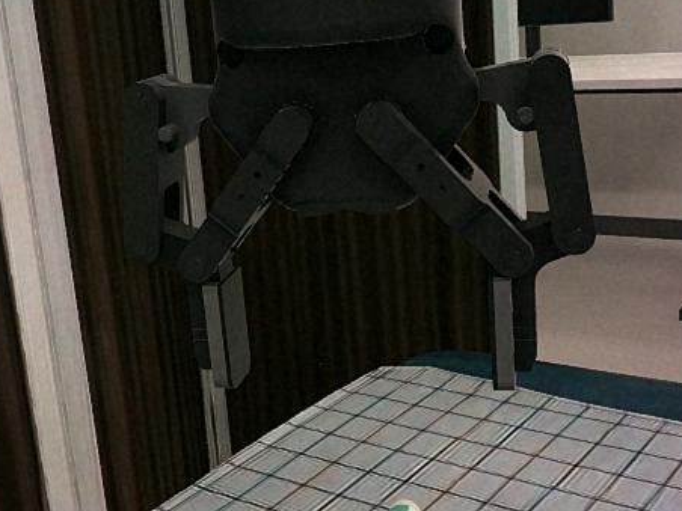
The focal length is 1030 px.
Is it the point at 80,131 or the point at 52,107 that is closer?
the point at 52,107

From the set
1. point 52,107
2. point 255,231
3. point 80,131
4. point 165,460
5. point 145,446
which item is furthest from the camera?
point 255,231

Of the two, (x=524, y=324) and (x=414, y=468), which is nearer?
(x=524, y=324)

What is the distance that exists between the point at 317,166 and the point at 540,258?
0.073 m

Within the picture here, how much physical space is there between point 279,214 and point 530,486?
2.068 feet

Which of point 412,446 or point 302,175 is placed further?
point 412,446

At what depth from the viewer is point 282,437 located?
3.313 ft

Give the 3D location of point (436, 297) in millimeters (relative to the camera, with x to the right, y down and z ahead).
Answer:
(137, 61, 1490)

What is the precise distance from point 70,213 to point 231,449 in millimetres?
642

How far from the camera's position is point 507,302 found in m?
0.316

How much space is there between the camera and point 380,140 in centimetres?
30.1

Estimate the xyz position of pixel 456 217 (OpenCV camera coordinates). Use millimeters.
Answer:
(34, -11, 306)

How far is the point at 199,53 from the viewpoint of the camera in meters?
1.331

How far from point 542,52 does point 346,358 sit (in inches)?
47.02

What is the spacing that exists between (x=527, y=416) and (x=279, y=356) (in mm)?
515

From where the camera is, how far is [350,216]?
56.28 inches

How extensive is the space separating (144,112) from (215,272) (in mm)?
57

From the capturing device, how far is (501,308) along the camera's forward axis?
0.317 m

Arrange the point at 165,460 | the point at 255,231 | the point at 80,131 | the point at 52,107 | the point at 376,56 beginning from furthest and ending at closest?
the point at 255,231 → the point at 165,460 → the point at 80,131 → the point at 52,107 → the point at 376,56

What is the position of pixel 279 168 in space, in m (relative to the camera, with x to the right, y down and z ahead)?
(-0.019, -0.027, 0.311)

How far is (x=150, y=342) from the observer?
3.816ft

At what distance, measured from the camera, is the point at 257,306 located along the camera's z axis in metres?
1.428

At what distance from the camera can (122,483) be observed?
1038 millimetres
